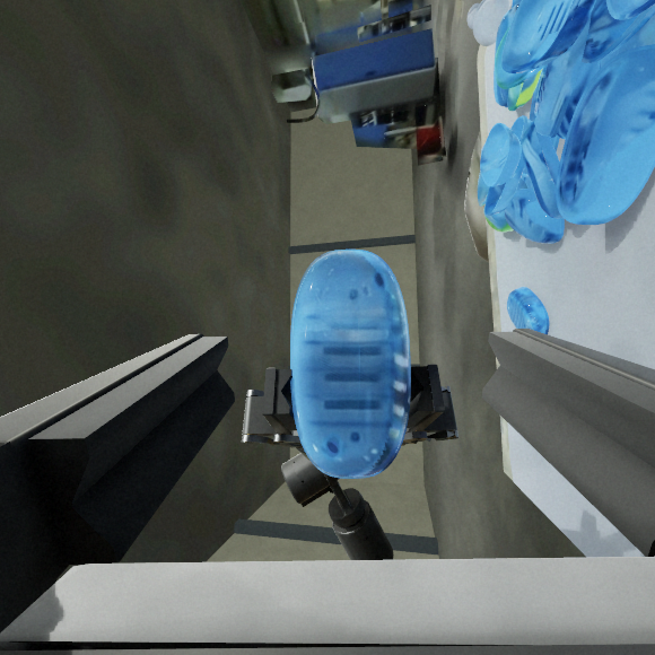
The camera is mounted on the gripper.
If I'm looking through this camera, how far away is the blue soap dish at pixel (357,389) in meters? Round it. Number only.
0.13
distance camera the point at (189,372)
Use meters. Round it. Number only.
0.07
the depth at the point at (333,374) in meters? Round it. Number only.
0.13
